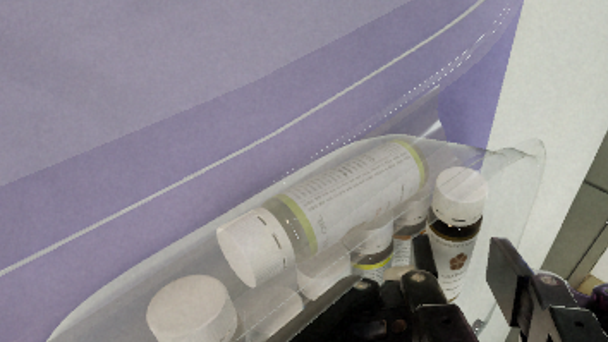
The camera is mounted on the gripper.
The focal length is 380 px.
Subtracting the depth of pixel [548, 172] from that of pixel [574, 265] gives 0.843 m.
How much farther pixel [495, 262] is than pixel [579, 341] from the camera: 0.069 m.
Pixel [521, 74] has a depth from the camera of 0.217 m.
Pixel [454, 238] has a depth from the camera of 0.143 m.
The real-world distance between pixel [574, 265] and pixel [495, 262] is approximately 1.476 m.
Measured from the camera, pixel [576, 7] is 0.223 m away.
